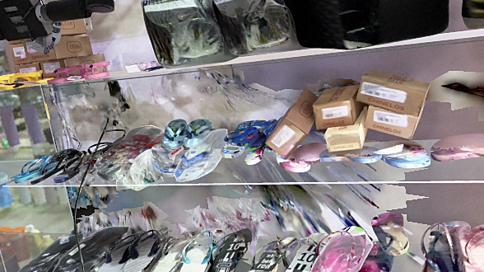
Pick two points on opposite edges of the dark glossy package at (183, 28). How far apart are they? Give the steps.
Actual size ≈ 17.8 cm
Edges: (149, 36), (218, 22)
Apparent size = sqrt((218 - 149)^2 + (36 - 22)^2) = 70 px
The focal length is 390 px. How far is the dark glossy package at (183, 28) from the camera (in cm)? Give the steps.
Depth = focal length * actual size / apparent size = 390 * 17.8 / 70 = 99.2 cm
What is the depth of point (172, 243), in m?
1.34
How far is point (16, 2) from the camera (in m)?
0.93
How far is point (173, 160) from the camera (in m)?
1.09
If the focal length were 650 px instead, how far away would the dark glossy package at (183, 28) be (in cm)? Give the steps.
Depth = focal length * actual size / apparent size = 650 * 17.8 / 70 = 165.3 cm
